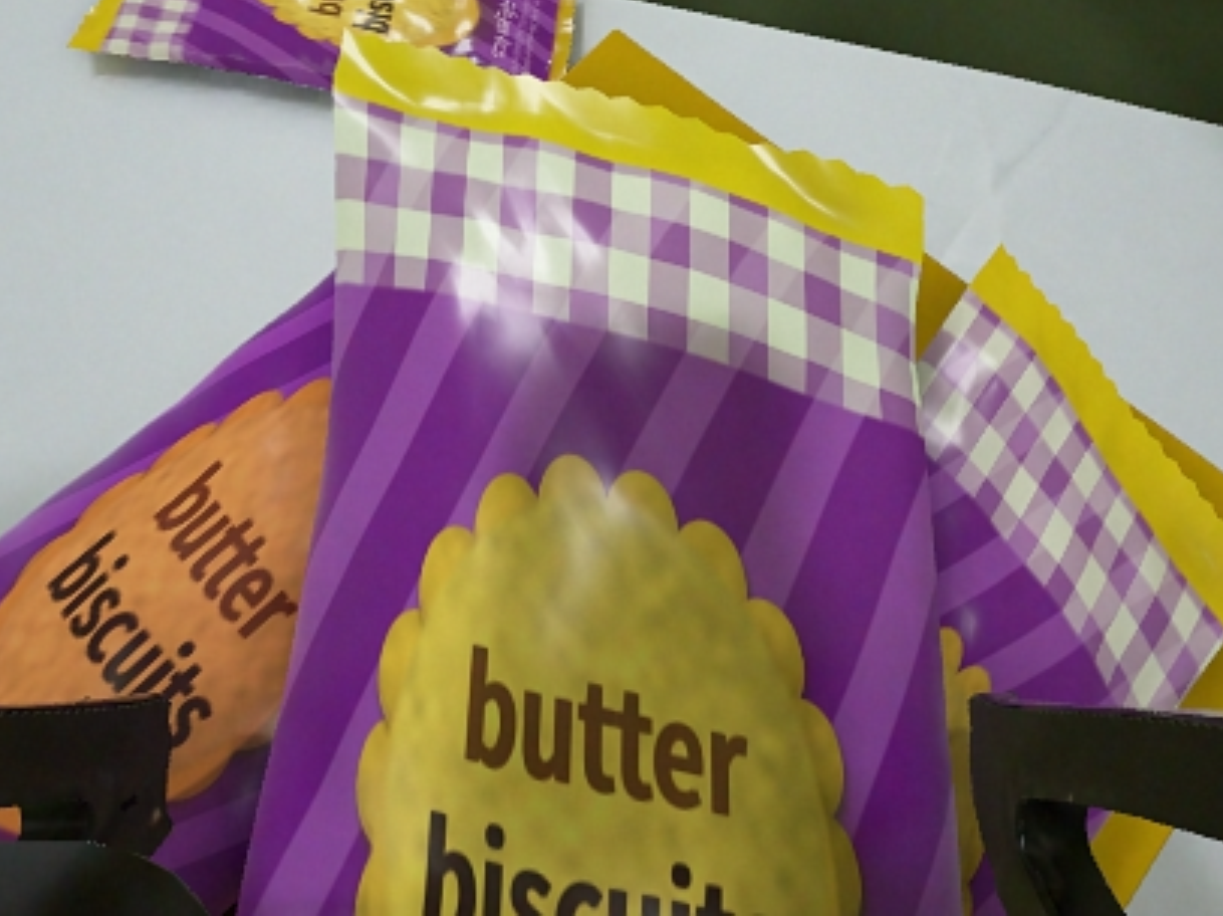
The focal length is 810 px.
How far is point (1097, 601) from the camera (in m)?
0.121
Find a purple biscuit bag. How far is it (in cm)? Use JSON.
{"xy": [552, 546], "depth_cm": 10.0}
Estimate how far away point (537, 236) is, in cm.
11.8
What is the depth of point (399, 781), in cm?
9.4
